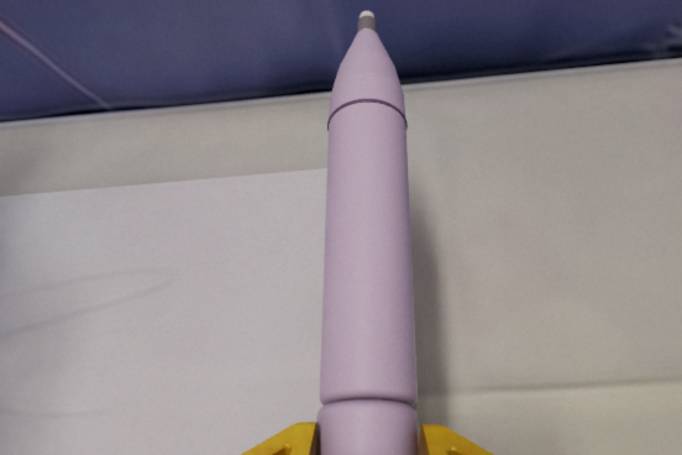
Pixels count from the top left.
### In this picture, how far from the camera is the light purple tapered cylinder at (360,323) in millimeters?
Roughly 115 mm

### Would the light purple tapered cylinder at (360,323) go between two walls 50 mm apart?
Yes

